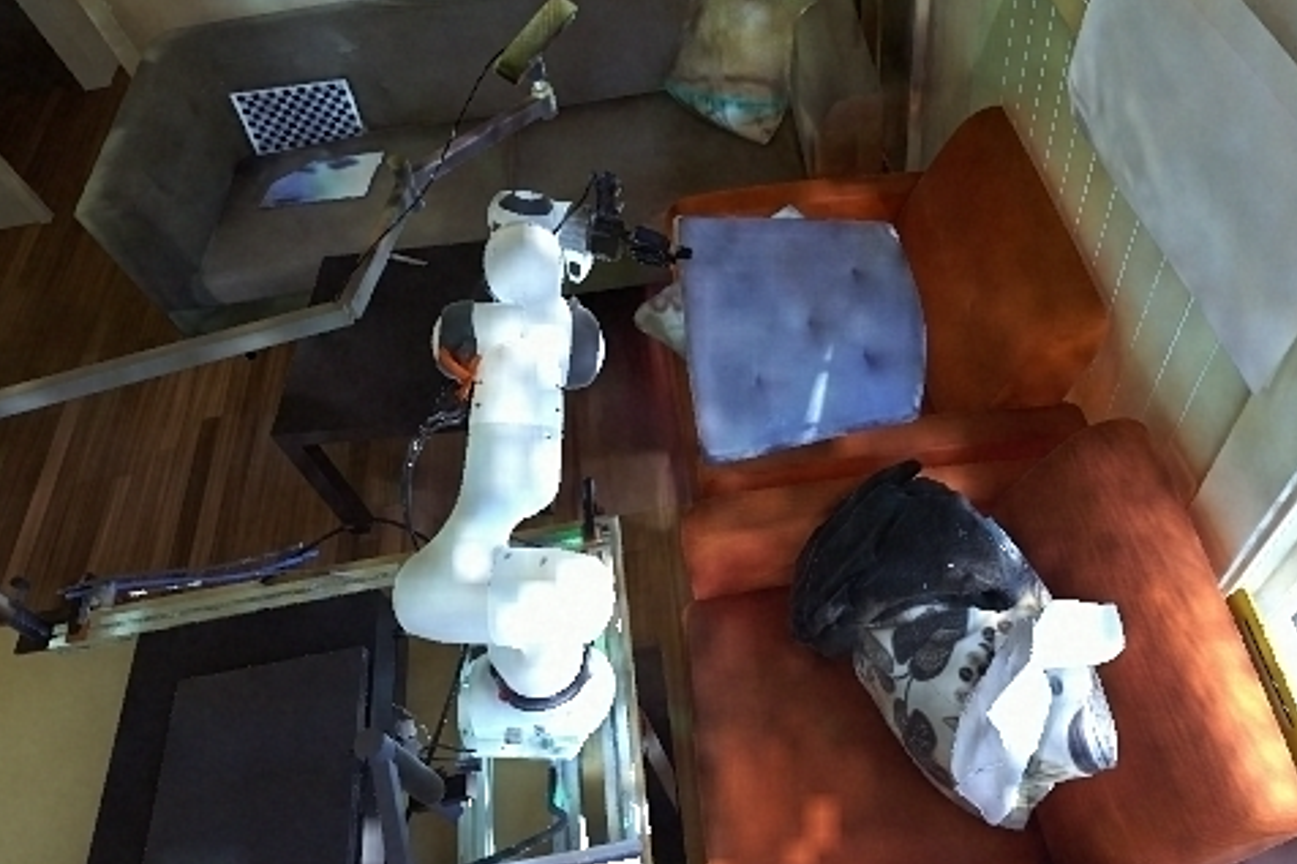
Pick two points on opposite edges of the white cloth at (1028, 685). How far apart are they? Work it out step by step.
Real size: about 31.9 cm
Endpoints: (956, 790), (1086, 602)
Apparent size = sqrt((1086 - 956)^2 + (790 - 602)^2) = 229 px
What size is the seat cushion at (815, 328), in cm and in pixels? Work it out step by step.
Real size: about 40.8 cm
Endpoints: (684, 341), (923, 318)
Apparent size = sqrt((923 - 684)^2 + (341 - 318)^2) = 240 px
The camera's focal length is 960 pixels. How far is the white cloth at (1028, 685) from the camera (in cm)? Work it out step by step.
Distance = focal length * real size / apparent size = 960 * 31.9 / 229 = 133.7 cm
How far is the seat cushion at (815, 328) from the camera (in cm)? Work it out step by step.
Distance = focal length * real size / apparent size = 960 * 40.8 / 240 = 163.2 cm
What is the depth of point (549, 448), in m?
1.129
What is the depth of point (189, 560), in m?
2.516
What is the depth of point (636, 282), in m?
2.682
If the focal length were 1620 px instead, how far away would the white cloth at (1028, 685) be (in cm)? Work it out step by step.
Distance = focal length * real size / apparent size = 1620 * 31.9 / 229 = 225.7 cm
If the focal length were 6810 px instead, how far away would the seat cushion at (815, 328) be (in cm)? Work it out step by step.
Distance = focal length * real size / apparent size = 6810 * 40.8 / 240 = 1157.7 cm
